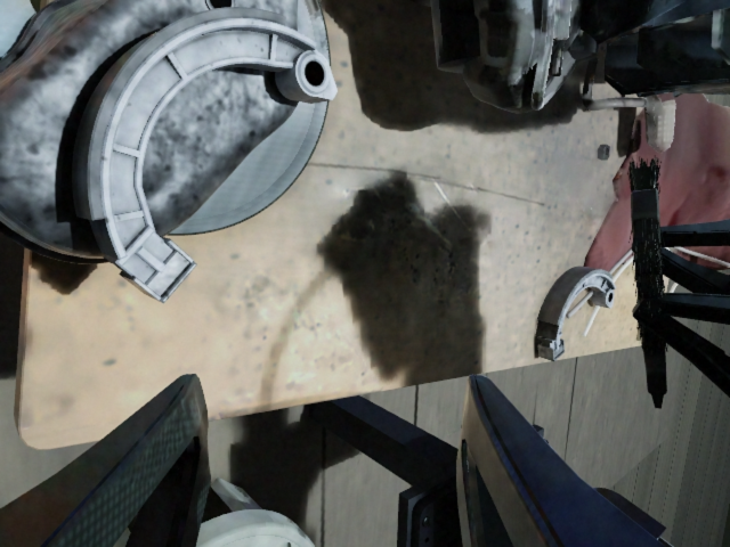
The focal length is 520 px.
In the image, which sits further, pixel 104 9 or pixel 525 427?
pixel 104 9

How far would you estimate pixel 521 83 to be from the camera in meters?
0.284

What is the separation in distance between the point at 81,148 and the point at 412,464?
1.588ft

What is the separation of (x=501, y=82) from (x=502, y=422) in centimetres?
24.1

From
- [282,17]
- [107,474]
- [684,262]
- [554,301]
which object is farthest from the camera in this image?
[554,301]

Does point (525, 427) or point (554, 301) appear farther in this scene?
point (554, 301)

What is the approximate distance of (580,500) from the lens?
6.6 cm

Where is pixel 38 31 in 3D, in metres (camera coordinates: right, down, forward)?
(-0.136, -0.101, 0.217)

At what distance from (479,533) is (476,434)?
0.020 metres

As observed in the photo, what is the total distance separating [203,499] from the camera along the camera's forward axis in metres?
0.101

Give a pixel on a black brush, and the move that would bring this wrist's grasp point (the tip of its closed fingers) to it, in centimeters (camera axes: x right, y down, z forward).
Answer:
(653, 275), offset (13.4, -2.5, 12.4)

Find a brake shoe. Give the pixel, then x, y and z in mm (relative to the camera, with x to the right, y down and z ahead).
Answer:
(148, 67), at (-76, -72, 184)

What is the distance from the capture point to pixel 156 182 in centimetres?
21.7

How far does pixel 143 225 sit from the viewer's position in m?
0.197

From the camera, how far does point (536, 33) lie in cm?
26.7

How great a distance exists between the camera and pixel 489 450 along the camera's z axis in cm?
8.1

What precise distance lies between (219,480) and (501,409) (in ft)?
2.038

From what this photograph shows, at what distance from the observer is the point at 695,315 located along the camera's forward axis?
0.233m

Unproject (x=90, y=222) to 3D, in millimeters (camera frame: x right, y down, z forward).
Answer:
(-104, -19, 199)
